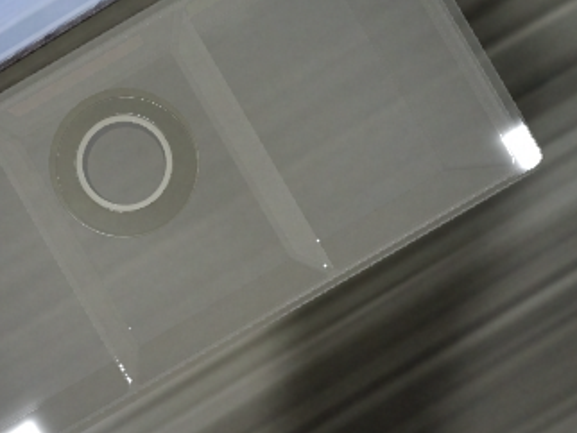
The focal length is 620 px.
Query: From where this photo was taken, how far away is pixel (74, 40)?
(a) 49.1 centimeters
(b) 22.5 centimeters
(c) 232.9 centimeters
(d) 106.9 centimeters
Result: b
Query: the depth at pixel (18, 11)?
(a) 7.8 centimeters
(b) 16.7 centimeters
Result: b
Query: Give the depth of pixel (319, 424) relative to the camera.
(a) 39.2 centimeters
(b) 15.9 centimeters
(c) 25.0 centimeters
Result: c
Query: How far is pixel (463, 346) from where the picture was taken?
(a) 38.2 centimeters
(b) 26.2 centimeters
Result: b
